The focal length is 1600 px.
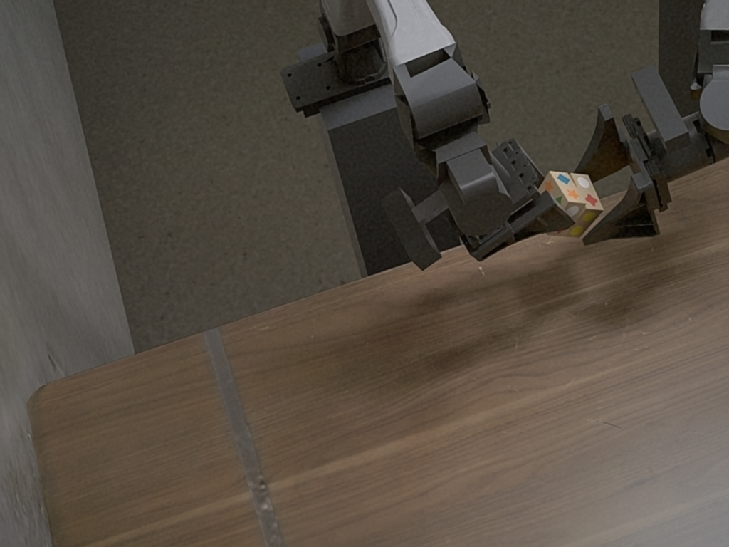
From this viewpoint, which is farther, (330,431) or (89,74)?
(89,74)

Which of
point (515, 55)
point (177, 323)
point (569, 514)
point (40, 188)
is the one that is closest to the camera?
point (569, 514)

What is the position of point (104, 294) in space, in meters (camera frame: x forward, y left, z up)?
(2.727, 0.445, -0.036)

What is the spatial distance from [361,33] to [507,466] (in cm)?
54.6

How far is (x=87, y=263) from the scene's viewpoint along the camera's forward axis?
2.648 metres

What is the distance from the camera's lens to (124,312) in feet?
9.529

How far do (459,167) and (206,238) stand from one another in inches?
60.25

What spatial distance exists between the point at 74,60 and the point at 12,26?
0.603 m

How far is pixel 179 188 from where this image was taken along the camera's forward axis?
305.9 cm

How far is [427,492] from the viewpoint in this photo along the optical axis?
1.701 meters

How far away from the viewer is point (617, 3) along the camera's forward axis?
313.9 centimetres

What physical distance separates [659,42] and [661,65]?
0.044m

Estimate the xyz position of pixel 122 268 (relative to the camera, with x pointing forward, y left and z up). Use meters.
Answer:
(2.980, 0.452, 0.010)

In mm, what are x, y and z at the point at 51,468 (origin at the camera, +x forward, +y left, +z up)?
(1784, 350, -218)

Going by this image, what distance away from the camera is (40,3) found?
315.3 centimetres

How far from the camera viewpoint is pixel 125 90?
10.533 feet

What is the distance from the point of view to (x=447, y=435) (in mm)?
1733

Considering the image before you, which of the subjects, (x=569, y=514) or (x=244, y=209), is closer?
(x=569, y=514)

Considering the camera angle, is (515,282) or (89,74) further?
(89,74)

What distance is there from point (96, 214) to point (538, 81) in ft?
2.881

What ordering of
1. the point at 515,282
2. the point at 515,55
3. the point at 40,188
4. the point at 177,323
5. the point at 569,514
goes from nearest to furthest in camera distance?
the point at 569,514
the point at 515,282
the point at 40,188
the point at 177,323
the point at 515,55

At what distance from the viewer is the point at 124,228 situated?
9.934 feet

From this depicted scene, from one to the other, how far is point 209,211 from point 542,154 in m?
0.636
